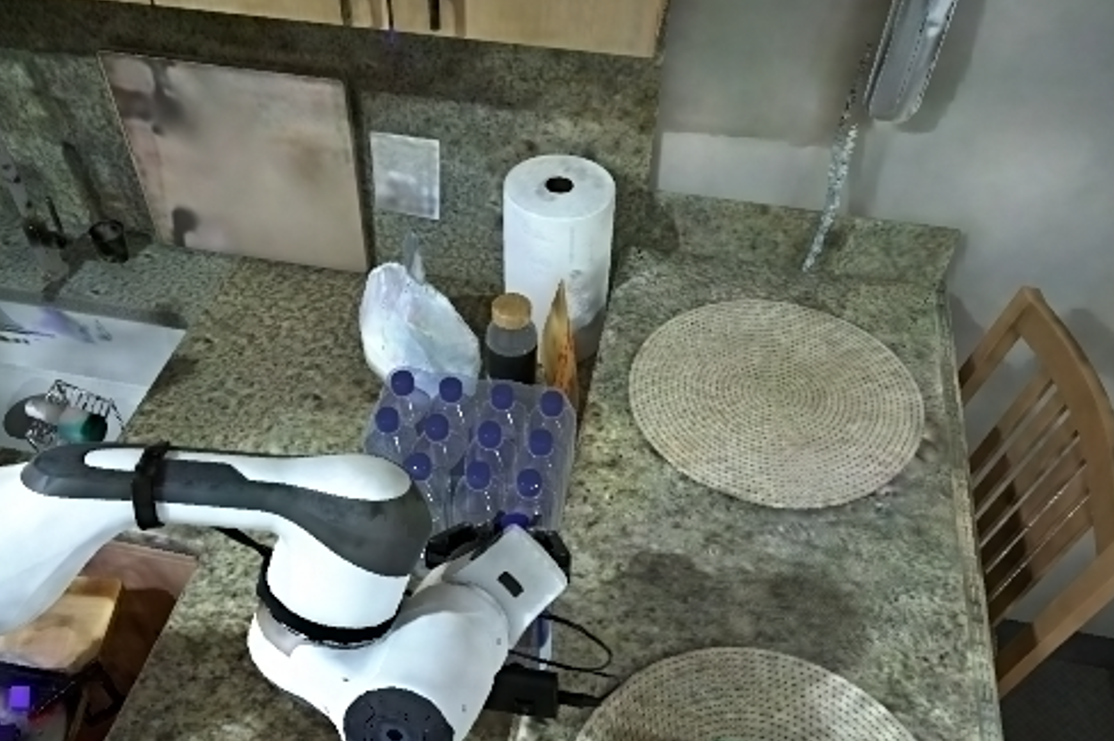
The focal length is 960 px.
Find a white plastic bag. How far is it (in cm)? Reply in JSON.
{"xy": [392, 305], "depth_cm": 138.8}
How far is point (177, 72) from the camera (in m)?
1.436
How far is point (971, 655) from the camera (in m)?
1.042
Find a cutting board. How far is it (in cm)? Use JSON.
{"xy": [287, 190], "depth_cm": 155.8}
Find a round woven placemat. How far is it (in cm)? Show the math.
Location: (765, 389)
Opposite edges: (630, 368), (921, 441)
Size in the image = √((921 − 630)² + (441 − 368)²) = 300 px
Real size ≈ 39.1 cm
Depth = focal length × real size ÷ size in the image = 960 × 39.1 ÷ 300 = 125.1 cm
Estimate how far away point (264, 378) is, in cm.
149.0
